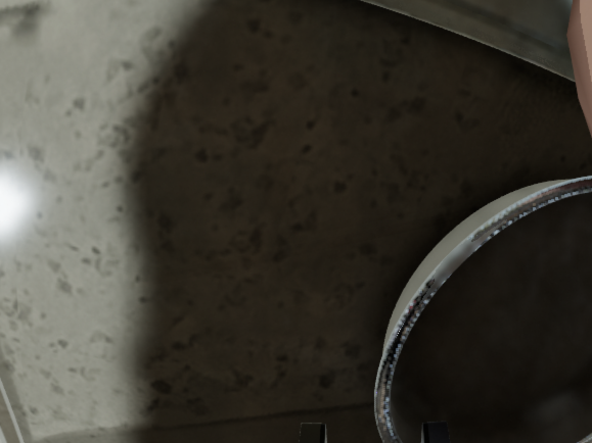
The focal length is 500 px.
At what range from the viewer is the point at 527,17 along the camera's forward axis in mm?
120

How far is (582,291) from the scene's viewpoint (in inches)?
6.73

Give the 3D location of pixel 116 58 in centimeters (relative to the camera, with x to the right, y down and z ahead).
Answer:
(-4.9, -4.3, 12.3)

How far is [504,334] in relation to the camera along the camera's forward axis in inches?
6.82

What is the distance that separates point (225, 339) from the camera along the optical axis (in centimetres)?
16.0

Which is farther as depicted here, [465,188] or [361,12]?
[465,188]

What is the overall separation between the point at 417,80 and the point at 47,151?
0.351ft

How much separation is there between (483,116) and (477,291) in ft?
0.201

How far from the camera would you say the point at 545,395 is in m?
0.192

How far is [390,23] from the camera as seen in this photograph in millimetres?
127

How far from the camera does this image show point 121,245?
14.3 cm

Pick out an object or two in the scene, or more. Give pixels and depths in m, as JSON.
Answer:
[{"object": "small dish", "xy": [527, 269], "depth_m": 0.163}]

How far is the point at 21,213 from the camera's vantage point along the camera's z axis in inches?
5.35

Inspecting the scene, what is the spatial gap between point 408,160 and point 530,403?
0.130 metres

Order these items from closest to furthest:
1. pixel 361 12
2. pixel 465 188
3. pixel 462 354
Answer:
pixel 361 12
pixel 465 188
pixel 462 354

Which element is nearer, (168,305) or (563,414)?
(168,305)

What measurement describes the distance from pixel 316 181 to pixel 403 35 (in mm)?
48

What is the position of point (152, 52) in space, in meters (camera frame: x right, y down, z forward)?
(-0.039, -0.044, 0.124)
